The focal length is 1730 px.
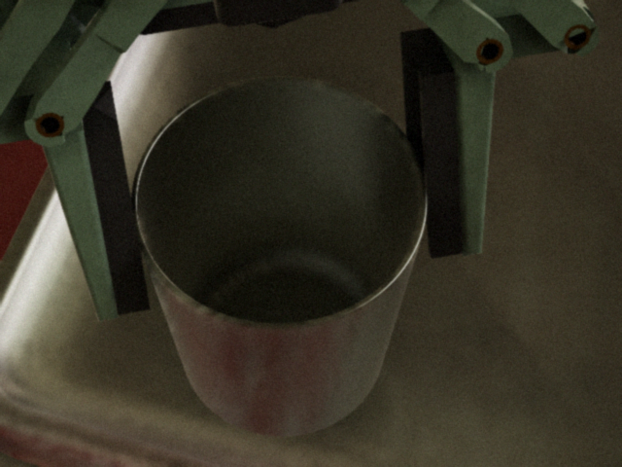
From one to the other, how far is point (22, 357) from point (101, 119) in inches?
5.67

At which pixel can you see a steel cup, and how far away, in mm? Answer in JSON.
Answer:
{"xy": [312, 176], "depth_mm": 441}

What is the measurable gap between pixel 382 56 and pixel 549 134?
6.0 cm

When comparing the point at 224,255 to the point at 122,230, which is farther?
the point at 224,255

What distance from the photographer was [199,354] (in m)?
0.41

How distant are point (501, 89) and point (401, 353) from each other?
99mm

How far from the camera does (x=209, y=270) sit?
0.46 metres

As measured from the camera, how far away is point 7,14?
0.38 metres

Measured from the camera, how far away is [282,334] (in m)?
0.38

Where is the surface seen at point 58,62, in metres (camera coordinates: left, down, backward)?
(0.054, -0.037, -0.372)

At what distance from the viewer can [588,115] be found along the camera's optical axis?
0.54 m

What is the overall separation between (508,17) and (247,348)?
3.71 inches

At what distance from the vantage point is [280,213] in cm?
45.5

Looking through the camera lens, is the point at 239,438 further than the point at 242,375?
Yes

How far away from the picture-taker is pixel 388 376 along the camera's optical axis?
49.8cm

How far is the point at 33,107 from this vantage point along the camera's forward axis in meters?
0.36

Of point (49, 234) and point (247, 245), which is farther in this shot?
point (49, 234)

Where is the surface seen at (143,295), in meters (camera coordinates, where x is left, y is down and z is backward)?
(0.038, 0.014, -0.397)
